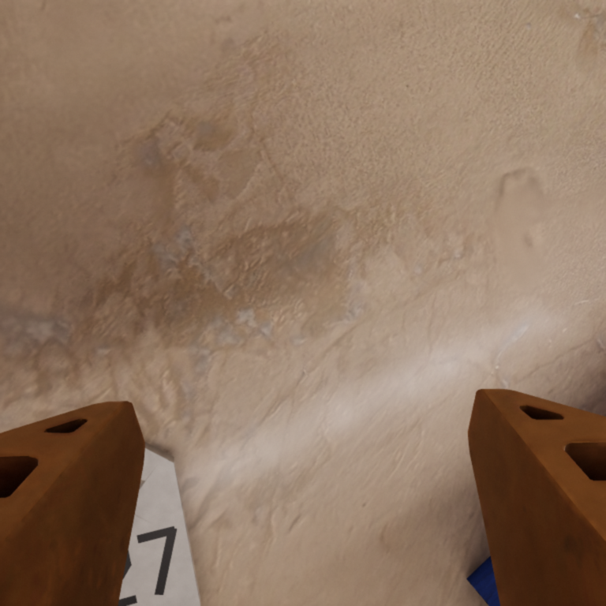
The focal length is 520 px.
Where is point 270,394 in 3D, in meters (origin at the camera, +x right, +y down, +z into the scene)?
(-0.012, 0.032, 0.182)

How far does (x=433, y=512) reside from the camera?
204 millimetres

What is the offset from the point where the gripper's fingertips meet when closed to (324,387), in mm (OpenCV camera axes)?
(8, 8, 88)

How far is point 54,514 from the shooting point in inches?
2.64

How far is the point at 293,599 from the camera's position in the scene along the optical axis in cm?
19.5

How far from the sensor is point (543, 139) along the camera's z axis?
0.638ft

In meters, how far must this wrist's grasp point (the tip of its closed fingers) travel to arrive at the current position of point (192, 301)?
0.09

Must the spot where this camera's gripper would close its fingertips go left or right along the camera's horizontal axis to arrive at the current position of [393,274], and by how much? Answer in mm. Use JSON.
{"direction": "right", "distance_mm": 33}

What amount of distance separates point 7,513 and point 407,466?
0.16 m

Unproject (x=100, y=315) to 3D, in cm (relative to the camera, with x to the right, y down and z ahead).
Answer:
(-6.5, 0.4, 16.6)

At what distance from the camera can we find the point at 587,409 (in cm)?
21.6

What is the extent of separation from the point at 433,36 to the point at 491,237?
7.4 cm

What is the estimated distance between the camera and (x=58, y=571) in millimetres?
68

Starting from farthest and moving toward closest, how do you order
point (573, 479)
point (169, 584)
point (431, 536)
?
point (431, 536), point (169, 584), point (573, 479)

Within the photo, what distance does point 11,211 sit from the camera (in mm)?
156

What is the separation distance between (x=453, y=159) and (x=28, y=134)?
14.0cm

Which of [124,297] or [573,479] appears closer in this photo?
[573,479]

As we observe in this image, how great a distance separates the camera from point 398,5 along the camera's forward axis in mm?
175

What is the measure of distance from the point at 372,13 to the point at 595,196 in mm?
111

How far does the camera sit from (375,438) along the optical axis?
0.637 feet

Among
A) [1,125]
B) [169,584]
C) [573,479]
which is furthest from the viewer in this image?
[169,584]

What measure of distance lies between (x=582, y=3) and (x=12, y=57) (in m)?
0.20

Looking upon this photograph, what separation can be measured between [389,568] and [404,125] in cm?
16.7

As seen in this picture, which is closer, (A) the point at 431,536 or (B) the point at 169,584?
(B) the point at 169,584

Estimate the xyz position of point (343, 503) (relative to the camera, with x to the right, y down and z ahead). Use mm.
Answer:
(15, 75, 195)

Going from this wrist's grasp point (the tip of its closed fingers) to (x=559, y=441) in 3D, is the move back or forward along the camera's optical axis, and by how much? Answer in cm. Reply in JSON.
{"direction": "back", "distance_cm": 2.7}

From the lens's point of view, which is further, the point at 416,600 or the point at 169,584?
the point at 416,600
